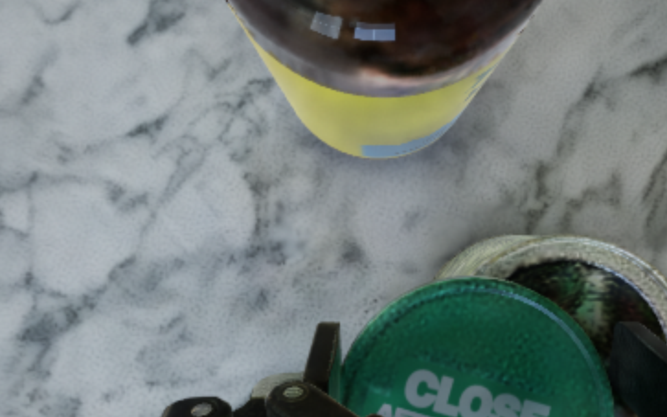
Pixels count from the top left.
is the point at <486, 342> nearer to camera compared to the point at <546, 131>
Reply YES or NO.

YES.

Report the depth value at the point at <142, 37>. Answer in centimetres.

Its depth is about 23.1 cm.

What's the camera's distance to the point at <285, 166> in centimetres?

The depth is 22.3 cm.

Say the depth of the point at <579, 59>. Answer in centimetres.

That's 21.5 cm.

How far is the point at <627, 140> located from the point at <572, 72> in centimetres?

It's about 3.9 cm.

